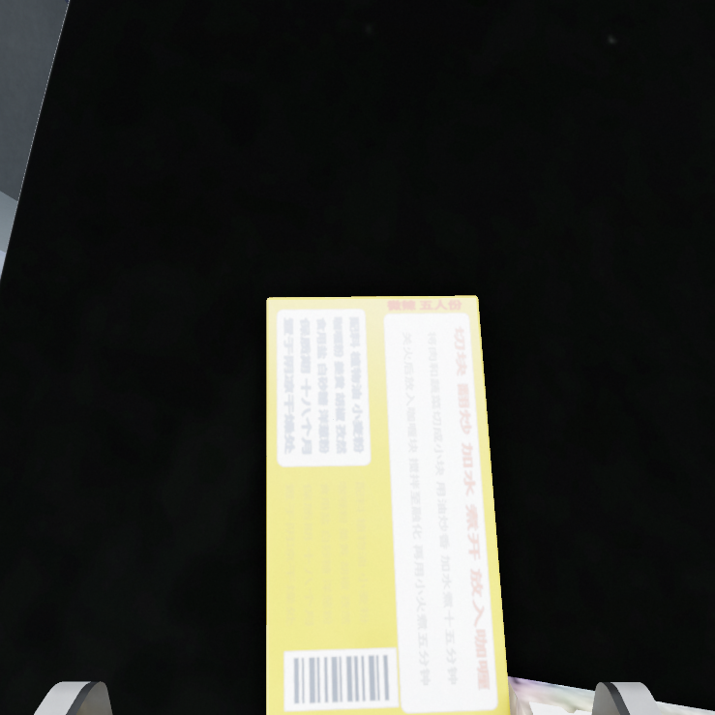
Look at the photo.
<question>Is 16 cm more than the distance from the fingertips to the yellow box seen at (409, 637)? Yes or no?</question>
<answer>Yes.</answer>
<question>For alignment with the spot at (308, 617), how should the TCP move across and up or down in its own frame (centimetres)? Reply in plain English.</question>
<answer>The alignment correction needed for the spot at (308, 617) in the end effector's frame is 1.8 cm to the left and 4.0 cm down.</answer>
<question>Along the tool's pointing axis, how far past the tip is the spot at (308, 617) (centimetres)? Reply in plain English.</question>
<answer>Ignoring sideways offset, the spot at (308, 617) is ahead of the fingertips along the gripper's axis by 5.7 cm.</answer>
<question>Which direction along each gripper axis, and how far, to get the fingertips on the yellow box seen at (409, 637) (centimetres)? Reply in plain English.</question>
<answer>The hand-frame displacement from the fingertips to the yellow box seen at (409, 637) is 1.4 cm to the right, 4.7 cm down and 5.6 cm forward.</answer>
